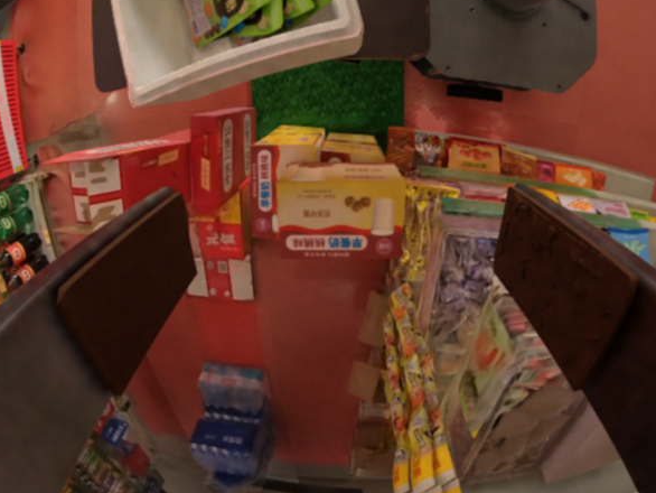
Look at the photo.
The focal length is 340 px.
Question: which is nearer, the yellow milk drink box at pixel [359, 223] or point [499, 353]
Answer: Pretty sure it's point [499, 353].

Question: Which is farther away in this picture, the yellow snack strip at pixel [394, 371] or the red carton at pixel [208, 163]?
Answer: The red carton is further.

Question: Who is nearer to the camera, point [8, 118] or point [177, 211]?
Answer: point [177, 211]

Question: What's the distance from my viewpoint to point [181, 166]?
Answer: Roughly 82.5 cm.

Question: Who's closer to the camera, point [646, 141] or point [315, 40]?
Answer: I'd say point [315, 40].

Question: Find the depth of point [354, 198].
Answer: 68.7 cm from the camera.

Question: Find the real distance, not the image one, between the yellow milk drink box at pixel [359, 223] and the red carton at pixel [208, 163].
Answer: I'd say 45.7 cm.

